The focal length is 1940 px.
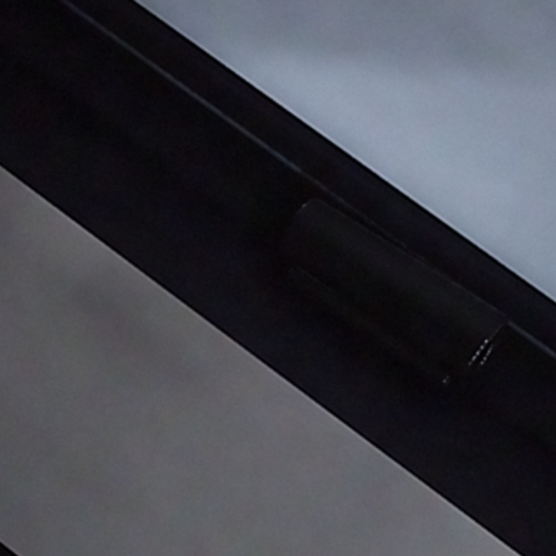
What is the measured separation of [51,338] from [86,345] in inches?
0.77

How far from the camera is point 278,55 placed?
306 millimetres

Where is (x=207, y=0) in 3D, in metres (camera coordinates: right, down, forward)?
(-0.011, -0.044, 0.308)

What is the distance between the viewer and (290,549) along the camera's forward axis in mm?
996

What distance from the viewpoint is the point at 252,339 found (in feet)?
0.991

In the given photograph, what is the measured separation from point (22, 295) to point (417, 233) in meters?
0.753

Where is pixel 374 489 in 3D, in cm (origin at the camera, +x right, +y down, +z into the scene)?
(5.1, 11.1, 101.9)

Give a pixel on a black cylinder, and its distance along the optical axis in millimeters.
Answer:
[427,336], 303 millimeters

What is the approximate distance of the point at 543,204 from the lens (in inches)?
11.37

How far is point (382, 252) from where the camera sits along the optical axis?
12.09 inches

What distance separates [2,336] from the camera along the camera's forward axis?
3.390 feet

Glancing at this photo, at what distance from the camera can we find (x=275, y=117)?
1.034ft

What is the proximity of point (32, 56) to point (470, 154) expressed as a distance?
0.273 feet

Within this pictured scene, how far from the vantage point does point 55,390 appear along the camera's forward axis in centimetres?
102.2
